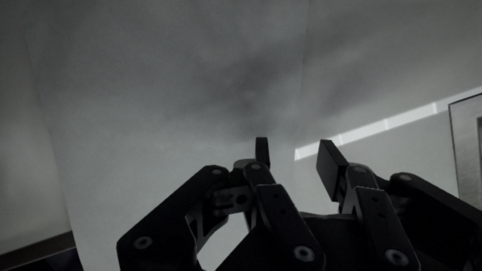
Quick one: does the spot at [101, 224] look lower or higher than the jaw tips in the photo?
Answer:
lower
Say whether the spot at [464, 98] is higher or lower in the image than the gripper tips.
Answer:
higher
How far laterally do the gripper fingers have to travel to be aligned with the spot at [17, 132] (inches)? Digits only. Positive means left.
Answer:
7.8
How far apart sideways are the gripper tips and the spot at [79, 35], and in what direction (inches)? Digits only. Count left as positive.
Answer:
5.4
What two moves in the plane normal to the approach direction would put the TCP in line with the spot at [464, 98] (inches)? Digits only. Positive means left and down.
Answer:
-4.6, -1.2
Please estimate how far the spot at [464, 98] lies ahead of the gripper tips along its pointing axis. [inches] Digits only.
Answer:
0.9
